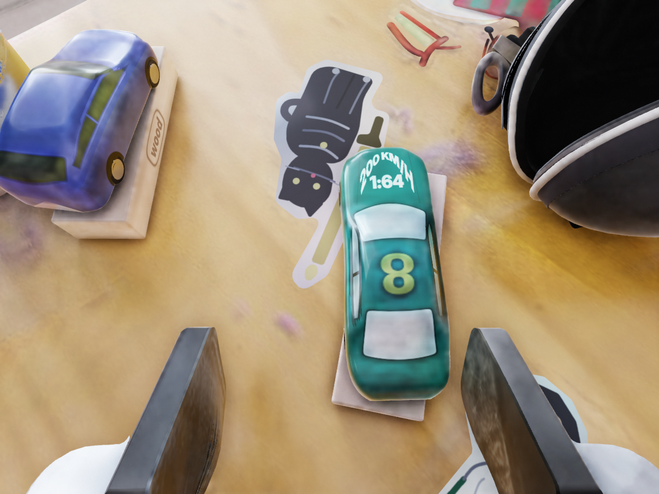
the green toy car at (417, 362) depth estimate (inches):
4
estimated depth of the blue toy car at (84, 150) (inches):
5
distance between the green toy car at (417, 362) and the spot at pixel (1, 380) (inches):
5
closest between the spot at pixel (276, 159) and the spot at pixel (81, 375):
spot at pixel (81, 375)
